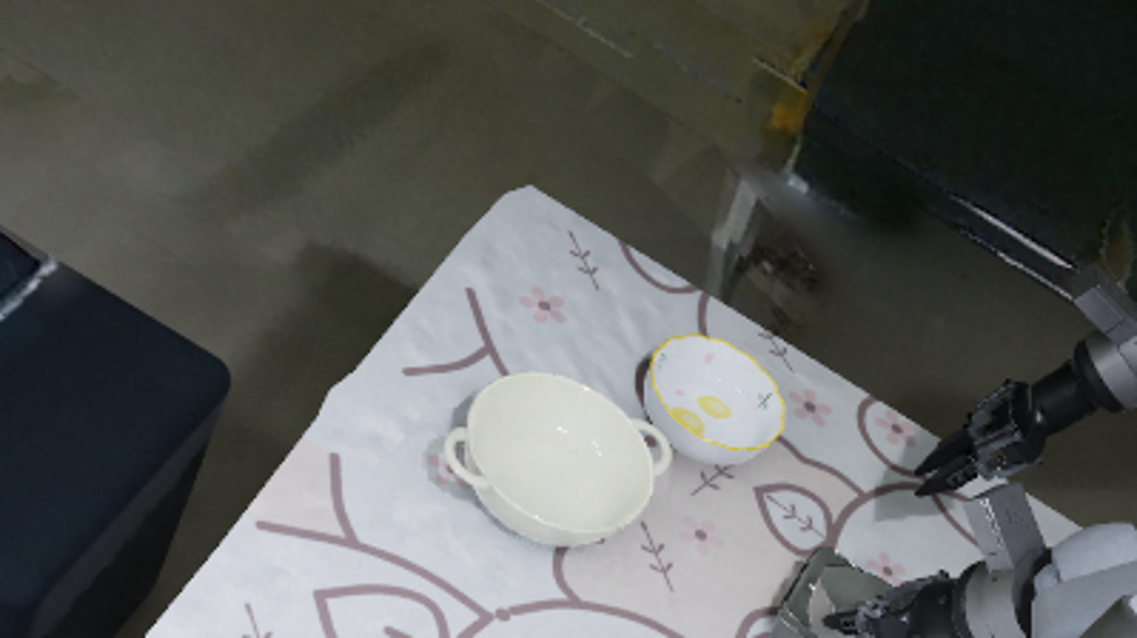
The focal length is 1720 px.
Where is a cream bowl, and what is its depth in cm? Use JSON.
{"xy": [537, 431], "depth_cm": 155.8}
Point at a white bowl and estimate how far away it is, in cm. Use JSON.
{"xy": [722, 397], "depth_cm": 169.9}
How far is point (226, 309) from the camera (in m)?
2.53
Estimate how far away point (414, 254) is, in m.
2.77
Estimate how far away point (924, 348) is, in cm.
320.3
